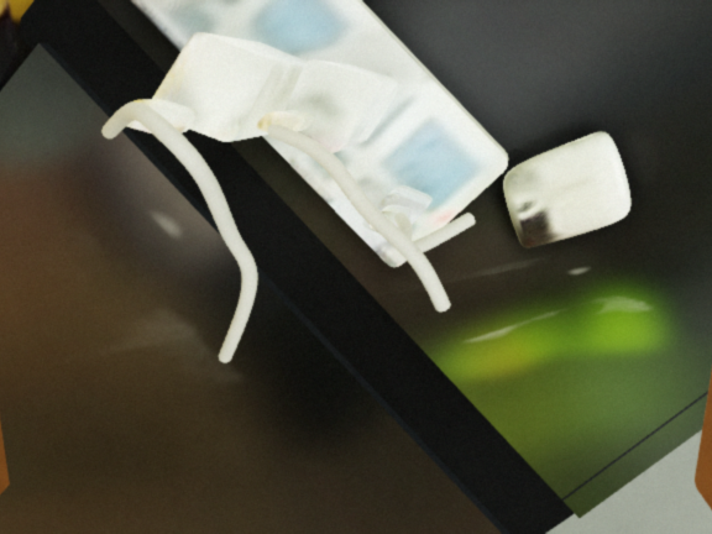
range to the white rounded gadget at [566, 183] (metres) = 0.31
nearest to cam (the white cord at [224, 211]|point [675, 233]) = white cord at [224, 211]
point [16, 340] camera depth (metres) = 0.43
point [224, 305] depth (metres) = 0.39
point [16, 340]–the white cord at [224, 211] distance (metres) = 0.28
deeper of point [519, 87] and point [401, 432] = point [401, 432]
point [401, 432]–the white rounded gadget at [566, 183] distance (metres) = 0.16
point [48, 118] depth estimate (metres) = 0.39
